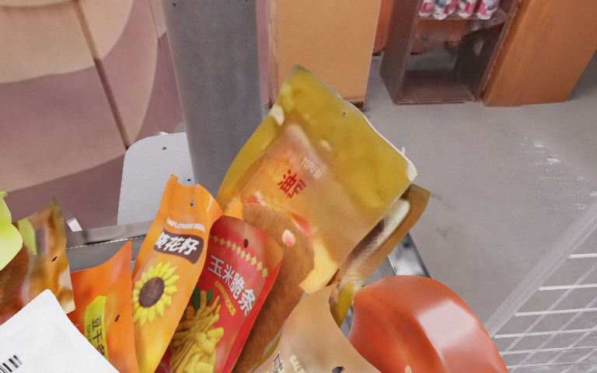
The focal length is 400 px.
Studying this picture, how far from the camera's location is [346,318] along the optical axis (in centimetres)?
40.9

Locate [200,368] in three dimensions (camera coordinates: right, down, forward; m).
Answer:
(-0.085, 0.159, 0.346)

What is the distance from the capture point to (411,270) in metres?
0.28

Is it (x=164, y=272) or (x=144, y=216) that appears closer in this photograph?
(x=164, y=272)

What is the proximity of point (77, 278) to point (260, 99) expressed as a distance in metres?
0.50

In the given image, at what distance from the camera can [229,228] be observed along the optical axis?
369 millimetres

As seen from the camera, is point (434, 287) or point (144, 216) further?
point (144, 216)

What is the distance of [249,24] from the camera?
26.56 inches

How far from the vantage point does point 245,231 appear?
13.91 inches

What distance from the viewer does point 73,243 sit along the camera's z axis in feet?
1.51

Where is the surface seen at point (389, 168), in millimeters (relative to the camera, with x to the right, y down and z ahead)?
(64, -13, 282)

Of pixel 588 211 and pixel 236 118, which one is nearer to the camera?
pixel 588 211

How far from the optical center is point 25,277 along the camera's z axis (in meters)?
0.39

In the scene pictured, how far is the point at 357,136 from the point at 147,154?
0.92 m

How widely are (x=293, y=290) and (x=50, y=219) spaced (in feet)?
0.98

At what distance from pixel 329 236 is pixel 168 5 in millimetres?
510

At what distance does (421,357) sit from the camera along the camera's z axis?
217 mm
